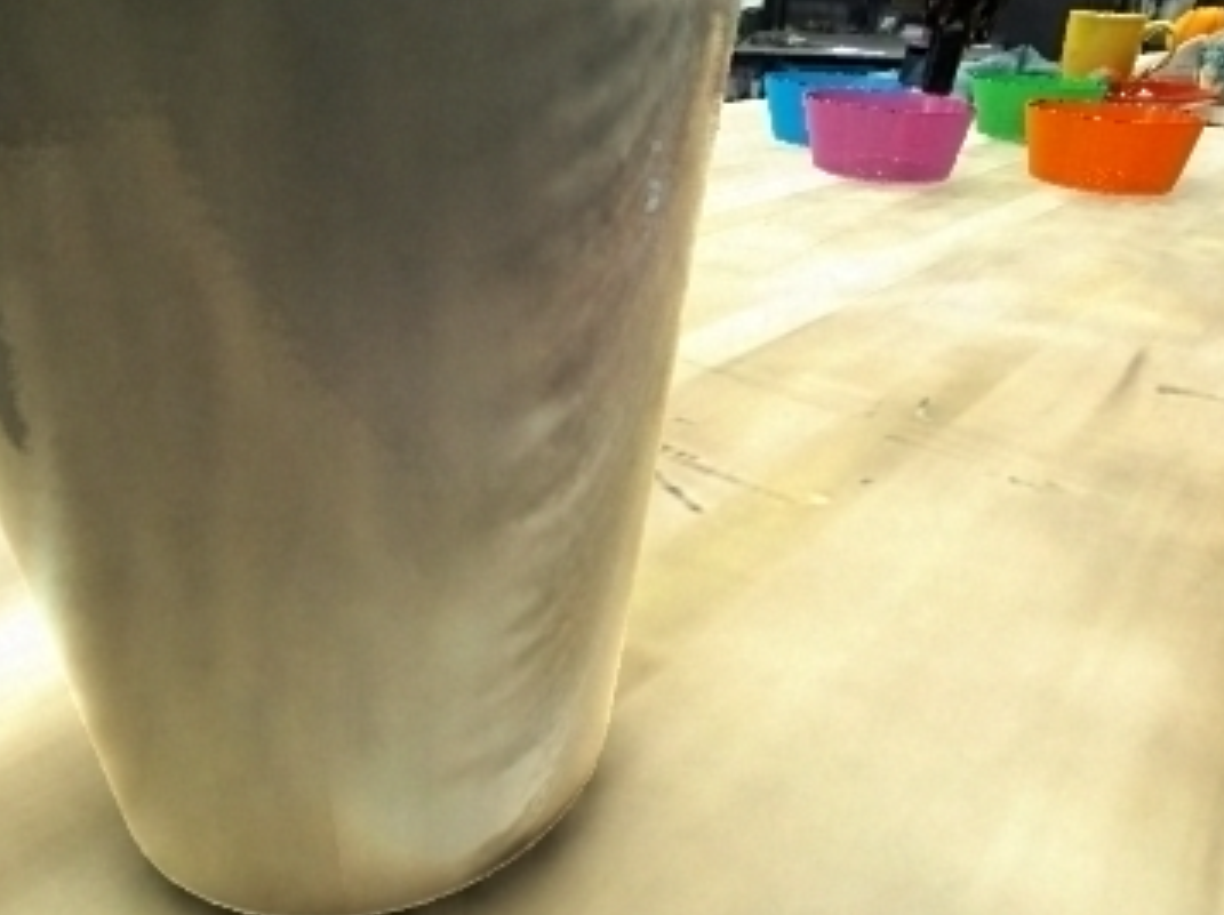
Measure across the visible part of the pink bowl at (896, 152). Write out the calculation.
True span ≈ 10.3 cm
Edges: (809, 137), (966, 137)
Span in the image = 966 - 809 = 157 px
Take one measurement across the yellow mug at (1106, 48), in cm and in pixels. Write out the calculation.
True span ≈ 12.2 cm
Edges: (1066, 38), (1168, 64)
Span in the image = sqrt((1168 - 1066)^2 + (64 - 38)^2) = 105 px
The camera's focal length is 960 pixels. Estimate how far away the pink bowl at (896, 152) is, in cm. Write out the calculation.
Distance = focal length * true span / span in the image = 960 * 10.3 / 157 = 63.0 cm
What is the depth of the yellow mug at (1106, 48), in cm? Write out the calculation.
Distance = focal length * true span / span in the image = 960 * 12.2 / 105 = 111.5 cm
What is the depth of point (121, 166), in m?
0.075
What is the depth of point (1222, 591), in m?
0.217
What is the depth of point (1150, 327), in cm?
39.2
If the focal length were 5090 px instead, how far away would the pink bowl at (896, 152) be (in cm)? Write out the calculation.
Distance = focal length * true span / span in the image = 5090 * 10.3 / 157 = 333.9 cm
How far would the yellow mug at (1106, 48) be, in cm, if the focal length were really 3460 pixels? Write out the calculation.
Distance = focal length * true span / span in the image = 3460 * 12.2 / 105 = 402.0 cm
